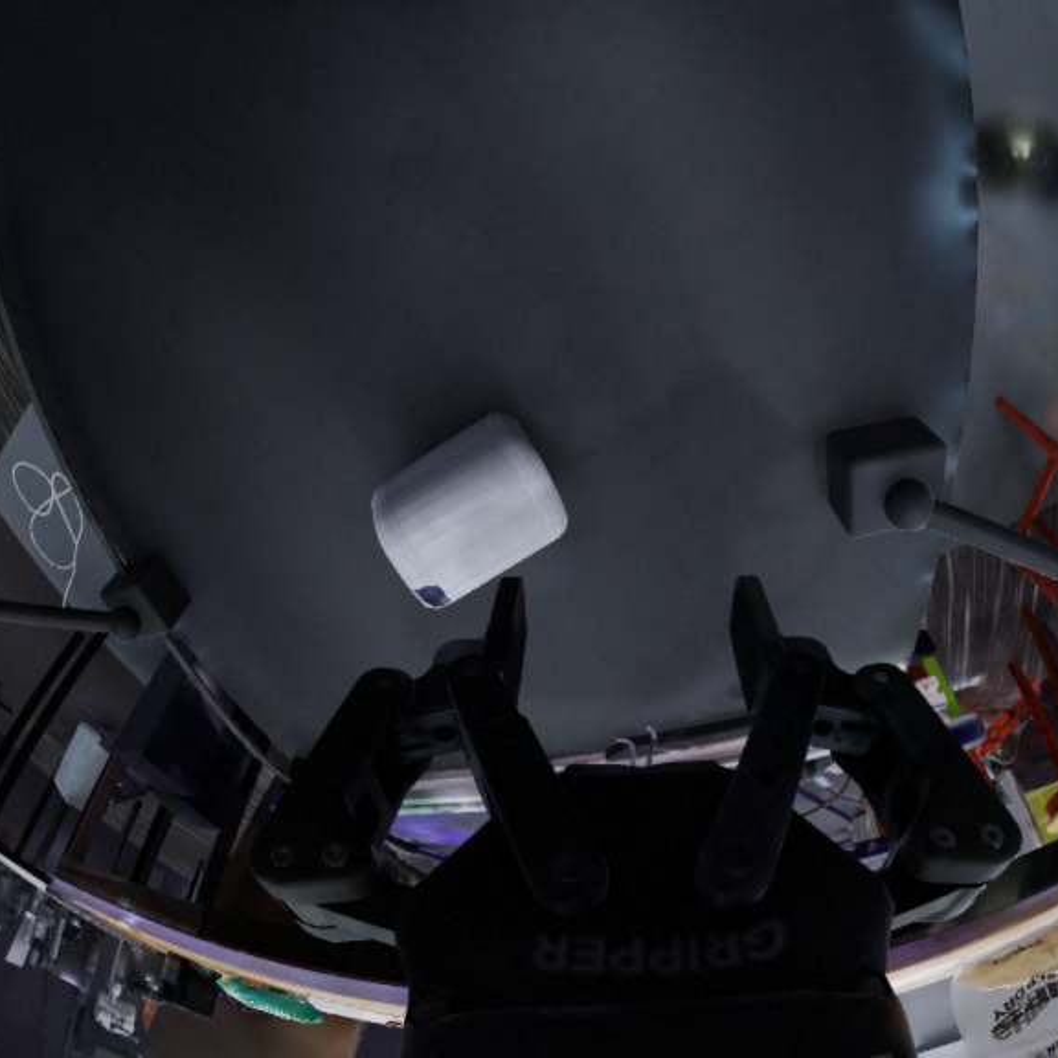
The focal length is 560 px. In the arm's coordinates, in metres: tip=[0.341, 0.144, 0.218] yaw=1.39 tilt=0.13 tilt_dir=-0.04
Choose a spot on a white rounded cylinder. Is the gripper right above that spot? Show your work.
White rounded cylinder: at (460, 498)
Spot straight below the gripper: (614, 416)
Error right in the picture ≈ -0.066 m
Error up in the picture ≈ -0.004 m
Picture right, in the arm's axes = (cos(yaw), sin(yaw)) = (cos(1.39), sin(1.39)) = (0.180, 0.984)
Picture up, in the arm's axes = (-sin(yaw), cos(yaw)) = (-0.984, 0.180)
Move = error right × picture right + error up × picture up = -0.066 × (0.180, 0.984) + (-0.004) × (-0.984, 0.180) = (-0.008, -0.066) m
Goal = tip + move = (0.341, 0.144) + (-0.008, -0.066) = (0.333, 0.078) m
Distance to move = √((-0.008)² + (-0.066)²) = 0.066 m
Lined up (within 0.02 m)? 0.066 ≥ 0.02, so no
